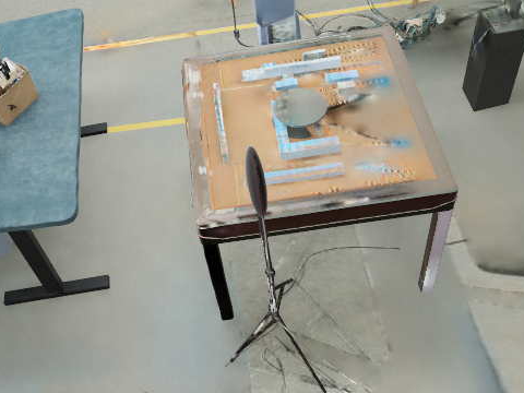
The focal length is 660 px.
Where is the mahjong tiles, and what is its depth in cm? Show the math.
Pixel: (340, 76)
Opposite edges: (325, 78), (358, 74)
Size in pixels = sqrt((358 - 325)**2 + (78 - 74)**2) = 33 px
Real size ~ 14.2 cm
Distance from the camera = focal length * real size / size in pixels = 660 * 14.2 / 33 = 284.0 cm
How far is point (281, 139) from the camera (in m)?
2.709
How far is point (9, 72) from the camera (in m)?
2.904
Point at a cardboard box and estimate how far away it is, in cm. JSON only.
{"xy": [30, 93], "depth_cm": 306.6}
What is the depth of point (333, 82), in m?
2.897
